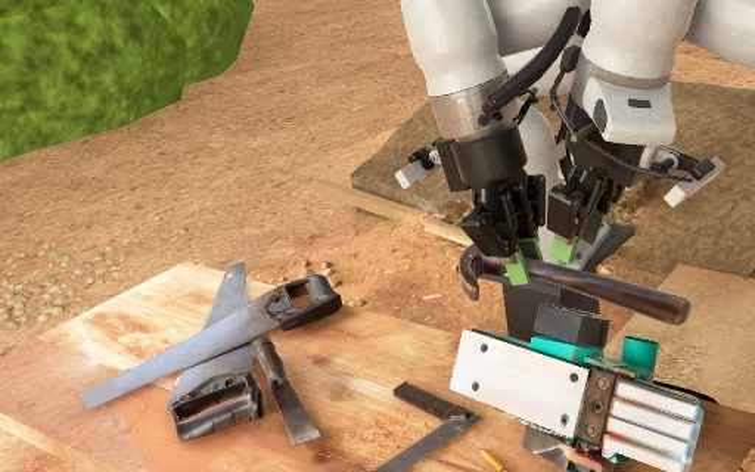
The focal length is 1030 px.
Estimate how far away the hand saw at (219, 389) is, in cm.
142.4
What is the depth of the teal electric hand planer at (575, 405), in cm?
114.7
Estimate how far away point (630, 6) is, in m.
0.897
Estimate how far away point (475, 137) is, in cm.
108.2
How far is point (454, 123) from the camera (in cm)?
107.2
